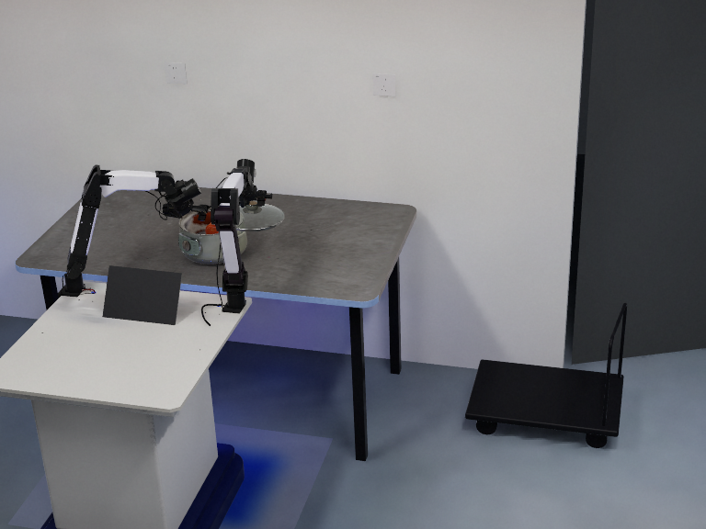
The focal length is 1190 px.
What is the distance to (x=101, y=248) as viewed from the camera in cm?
448.2

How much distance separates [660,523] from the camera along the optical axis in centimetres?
414.8

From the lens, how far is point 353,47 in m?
4.458

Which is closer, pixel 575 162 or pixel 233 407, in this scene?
pixel 575 162

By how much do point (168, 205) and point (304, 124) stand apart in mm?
785

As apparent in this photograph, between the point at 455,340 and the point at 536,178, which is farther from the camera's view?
the point at 455,340

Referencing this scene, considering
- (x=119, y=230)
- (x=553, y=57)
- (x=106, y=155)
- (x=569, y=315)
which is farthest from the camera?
(x=569, y=315)

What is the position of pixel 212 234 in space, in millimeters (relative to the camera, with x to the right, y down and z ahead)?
(-503, -107, 4257)

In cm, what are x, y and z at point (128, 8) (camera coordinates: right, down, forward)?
(-87.5, -99.6, 461.6)

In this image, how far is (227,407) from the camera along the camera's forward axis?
4.843 metres

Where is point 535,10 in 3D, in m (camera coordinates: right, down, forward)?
(0.649, -0.903, 4.217)

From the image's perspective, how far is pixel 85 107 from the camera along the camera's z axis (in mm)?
4883

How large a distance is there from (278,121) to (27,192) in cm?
124.9

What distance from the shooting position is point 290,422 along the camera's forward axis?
4736 mm

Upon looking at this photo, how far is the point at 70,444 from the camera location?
148.81 inches

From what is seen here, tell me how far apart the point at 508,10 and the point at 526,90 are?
30.7 cm

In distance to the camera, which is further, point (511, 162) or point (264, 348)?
point (264, 348)

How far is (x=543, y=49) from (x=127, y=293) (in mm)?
1715

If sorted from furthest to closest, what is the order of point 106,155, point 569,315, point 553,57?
point 569,315
point 106,155
point 553,57

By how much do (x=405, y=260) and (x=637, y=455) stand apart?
3.913 feet

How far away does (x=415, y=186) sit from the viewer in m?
4.677

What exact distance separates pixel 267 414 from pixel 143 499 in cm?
103.9

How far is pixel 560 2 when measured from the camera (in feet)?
13.715
